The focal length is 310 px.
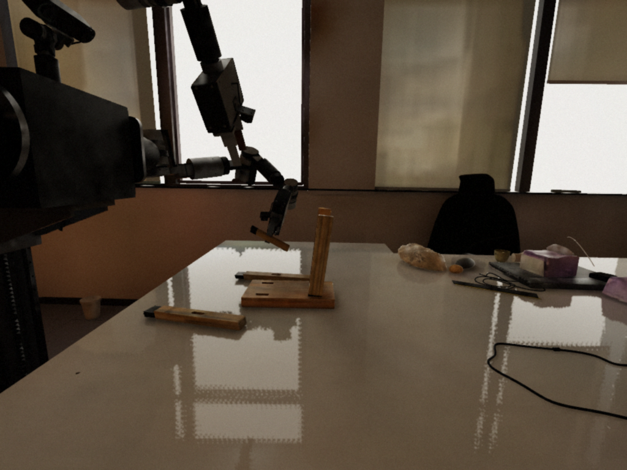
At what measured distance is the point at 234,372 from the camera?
20.28 inches

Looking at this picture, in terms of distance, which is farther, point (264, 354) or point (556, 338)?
point (556, 338)

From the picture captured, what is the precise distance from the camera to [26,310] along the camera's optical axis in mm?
860

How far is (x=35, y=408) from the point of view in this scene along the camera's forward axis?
429 millimetres

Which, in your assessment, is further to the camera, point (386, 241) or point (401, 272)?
point (386, 241)

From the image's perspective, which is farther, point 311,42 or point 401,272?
point 311,42

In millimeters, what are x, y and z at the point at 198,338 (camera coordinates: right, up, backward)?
(-232, -207, -621)

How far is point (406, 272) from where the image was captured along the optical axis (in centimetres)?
107.8

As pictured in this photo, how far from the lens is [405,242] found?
92.95 inches

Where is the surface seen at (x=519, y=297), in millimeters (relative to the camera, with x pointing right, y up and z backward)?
(577, -174, -865)

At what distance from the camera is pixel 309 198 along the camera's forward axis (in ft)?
7.604

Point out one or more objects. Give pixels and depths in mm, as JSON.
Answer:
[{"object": "wooden slotted seat board", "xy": [266, 289], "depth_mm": 818}, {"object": "wooden bar", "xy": [235, 324], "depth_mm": 647}, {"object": "dark grey rectangular slab", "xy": [580, 278], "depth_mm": 980}, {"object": "wooden crossbar", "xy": [271, 240], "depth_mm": 968}]

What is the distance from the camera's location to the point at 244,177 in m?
1.426

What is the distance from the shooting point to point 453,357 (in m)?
0.570

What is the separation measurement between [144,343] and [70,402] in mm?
161

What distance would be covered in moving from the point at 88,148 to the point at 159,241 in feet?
6.041

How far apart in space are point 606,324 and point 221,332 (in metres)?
0.868

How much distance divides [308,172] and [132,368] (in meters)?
2.007
